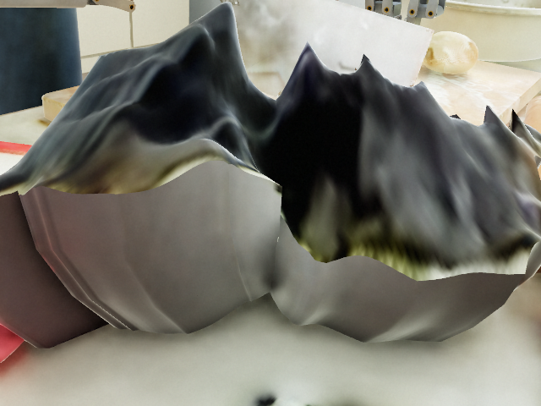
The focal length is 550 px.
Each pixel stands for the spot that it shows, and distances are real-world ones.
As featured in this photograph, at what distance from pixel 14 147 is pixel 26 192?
218 mm

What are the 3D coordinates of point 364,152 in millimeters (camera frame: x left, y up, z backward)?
(-43, 23, -254)

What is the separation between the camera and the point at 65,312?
0.804ft

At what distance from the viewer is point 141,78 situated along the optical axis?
23.8 centimetres

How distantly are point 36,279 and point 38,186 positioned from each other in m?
0.052

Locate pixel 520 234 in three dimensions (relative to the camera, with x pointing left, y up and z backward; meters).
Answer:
(-0.109, -0.014, -0.243)

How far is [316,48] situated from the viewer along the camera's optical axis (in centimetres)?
48.8

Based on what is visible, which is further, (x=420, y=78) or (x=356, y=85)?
(x=420, y=78)

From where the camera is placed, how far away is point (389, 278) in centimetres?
23.0

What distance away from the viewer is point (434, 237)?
0.237 m

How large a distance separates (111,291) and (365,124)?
0.137 meters

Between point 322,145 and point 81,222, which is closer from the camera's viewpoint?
point 81,222

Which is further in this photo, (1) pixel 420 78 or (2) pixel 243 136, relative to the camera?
(1) pixel 420 78

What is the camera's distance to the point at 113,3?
0.524 metres

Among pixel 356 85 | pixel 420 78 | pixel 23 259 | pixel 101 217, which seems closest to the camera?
pixel 101 217

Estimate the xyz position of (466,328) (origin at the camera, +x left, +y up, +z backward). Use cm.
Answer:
(-9.0, -5.8, -25.5)

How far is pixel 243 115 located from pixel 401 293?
0.105 metres

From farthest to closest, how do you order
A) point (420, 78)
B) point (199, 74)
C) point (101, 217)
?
point (420, 78) → point (199, 74) → point (101, 217)

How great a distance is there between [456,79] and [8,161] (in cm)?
47.8

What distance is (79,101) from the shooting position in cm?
24.0

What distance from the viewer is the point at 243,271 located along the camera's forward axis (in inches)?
9.91

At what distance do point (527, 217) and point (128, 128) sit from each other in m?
0.184

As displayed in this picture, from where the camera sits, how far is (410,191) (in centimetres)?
24.7
